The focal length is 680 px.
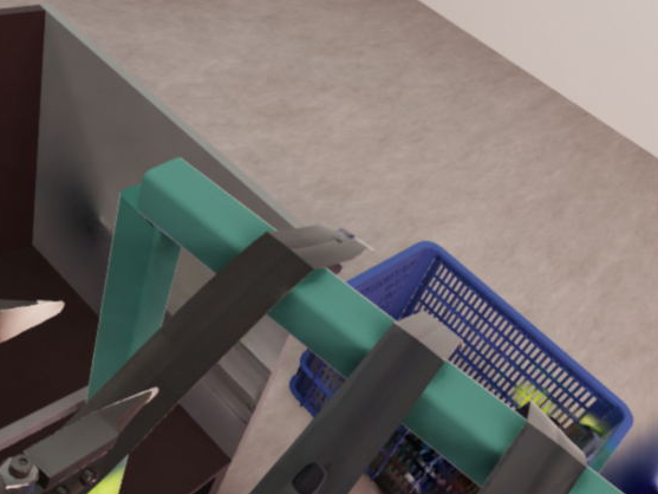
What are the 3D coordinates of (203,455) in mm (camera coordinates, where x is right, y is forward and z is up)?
(-207, 1111, -345)

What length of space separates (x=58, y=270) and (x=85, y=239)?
153 millimetres

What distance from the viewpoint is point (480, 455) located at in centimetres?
30.9

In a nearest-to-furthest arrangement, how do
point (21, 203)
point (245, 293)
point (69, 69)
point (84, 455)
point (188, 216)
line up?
point (84, 455) → point (245, 293) → point (188, 216) → point (69, 69) → point (21, 203)

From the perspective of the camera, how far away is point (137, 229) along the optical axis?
0.386 m

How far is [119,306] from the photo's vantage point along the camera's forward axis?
43.1 cm

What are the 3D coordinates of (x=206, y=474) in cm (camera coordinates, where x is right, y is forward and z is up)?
(-19.9, 108.8, -36.8)

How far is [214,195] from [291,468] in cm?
15.1

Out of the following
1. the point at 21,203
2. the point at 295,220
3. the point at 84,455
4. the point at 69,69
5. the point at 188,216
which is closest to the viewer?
the point at 84,455

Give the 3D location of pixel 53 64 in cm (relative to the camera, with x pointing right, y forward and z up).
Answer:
(-42.4, 104.3, 28.1)

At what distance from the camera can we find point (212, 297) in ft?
1.076

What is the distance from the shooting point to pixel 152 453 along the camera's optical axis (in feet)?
3.559

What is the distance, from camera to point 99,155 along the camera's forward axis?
3.446ft

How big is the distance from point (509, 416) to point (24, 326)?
215mm

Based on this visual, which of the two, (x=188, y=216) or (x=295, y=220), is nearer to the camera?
(x=188, y=216)

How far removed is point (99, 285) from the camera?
1198 mm

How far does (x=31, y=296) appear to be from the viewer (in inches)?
48.28

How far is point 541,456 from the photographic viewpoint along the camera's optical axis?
0.989 ft

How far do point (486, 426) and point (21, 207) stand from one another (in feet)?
3.694

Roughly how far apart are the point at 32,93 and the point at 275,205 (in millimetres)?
509

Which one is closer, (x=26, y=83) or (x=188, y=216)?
(x=188, y=216)

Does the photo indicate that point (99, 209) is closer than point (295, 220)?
No

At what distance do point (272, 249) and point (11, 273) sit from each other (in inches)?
42.03
